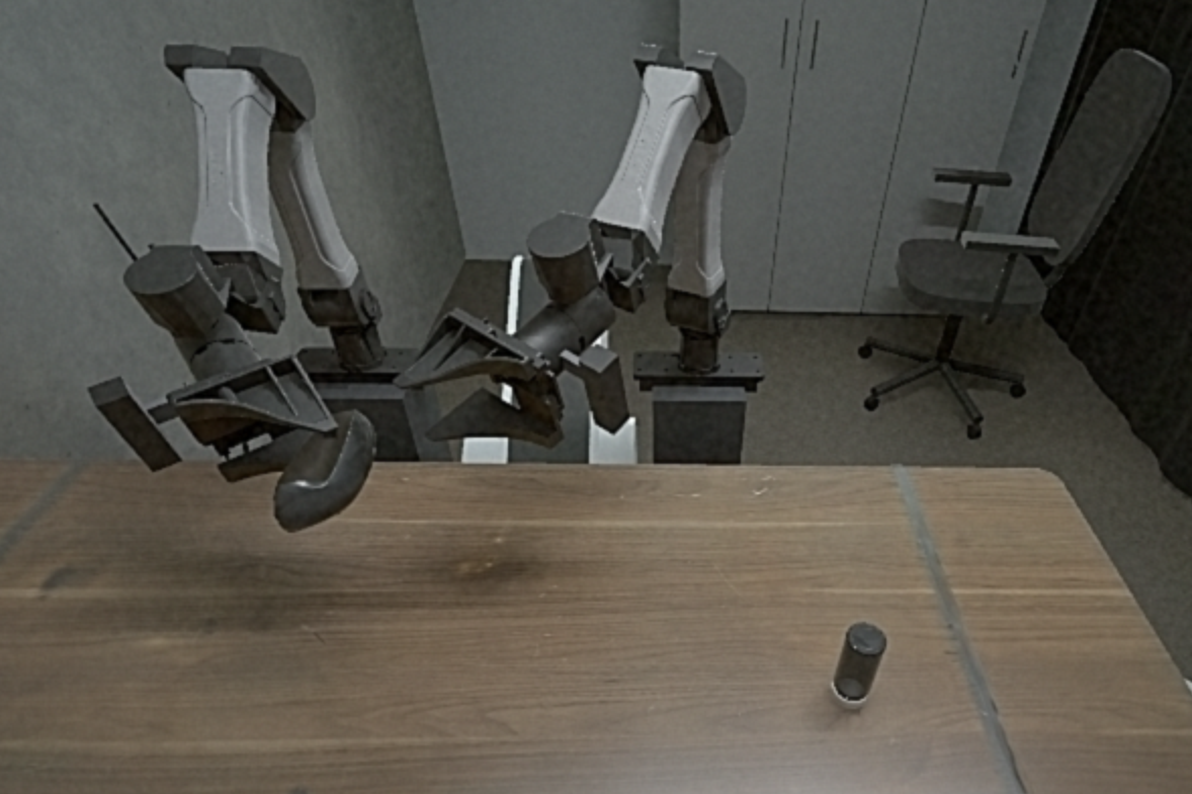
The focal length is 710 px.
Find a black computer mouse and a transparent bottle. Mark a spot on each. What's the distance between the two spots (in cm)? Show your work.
Black computer mouse: pixel (345, 468), depth ≈ 60.5 cm
Transparent bottle: pixel (859, 637), depth ≈ 63.5 cm
Difference across the image ≈ 46.8 cm
Depth difference = 63.5 - 60.5 = 3.0 cm
Straight-line distance = √(difference across the image² + depth difference²) = √(46.8² + 3.0²) = 46.9 cm
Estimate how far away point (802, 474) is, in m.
0.935
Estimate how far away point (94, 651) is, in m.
0.690
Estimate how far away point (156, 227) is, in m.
1.334
